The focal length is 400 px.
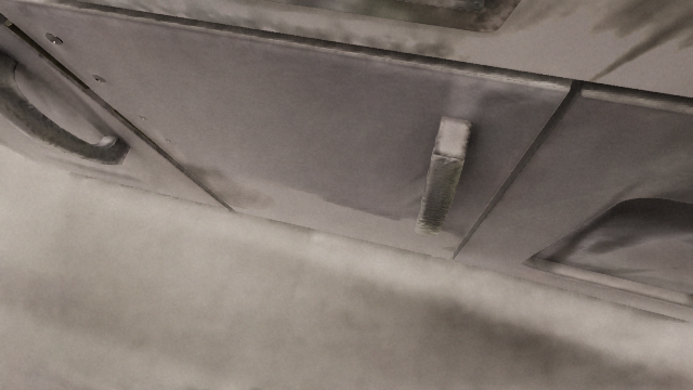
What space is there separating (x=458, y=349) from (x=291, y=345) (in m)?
0.175

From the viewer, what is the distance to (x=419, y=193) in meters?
0.249

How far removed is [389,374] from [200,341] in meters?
0.207

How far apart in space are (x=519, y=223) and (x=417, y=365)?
0.229 m

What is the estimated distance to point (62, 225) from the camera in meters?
0.505

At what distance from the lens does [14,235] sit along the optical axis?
0.506 metres

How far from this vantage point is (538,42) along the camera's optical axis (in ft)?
0.374

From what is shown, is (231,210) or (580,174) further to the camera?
(231,210)

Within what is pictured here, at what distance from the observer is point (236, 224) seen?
48.4 cm

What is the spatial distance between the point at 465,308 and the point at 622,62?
0.356m

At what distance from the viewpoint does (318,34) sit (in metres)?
0.135

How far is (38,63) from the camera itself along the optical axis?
0.213 metres

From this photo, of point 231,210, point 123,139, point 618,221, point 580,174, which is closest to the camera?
point 580,174

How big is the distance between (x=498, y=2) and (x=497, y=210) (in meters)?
0.158

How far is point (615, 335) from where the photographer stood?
15.97 inches

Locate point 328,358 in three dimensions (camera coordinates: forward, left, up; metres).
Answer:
(0.423, 0.019, -0.172)

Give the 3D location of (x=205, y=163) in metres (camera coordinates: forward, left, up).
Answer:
(0.305, 0.107, 0.024)

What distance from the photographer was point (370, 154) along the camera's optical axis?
0.701 feet

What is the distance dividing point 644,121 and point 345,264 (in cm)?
35.4

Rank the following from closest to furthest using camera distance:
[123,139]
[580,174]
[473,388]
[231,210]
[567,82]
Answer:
[567,82] < [580,174] < [123,139] < [473,388] < [231,210]

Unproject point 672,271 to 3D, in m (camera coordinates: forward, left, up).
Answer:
(0.277, -0.226, -0.053)

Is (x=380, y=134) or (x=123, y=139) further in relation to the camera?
(x=123, y=139)

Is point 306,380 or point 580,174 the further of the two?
point 306,380
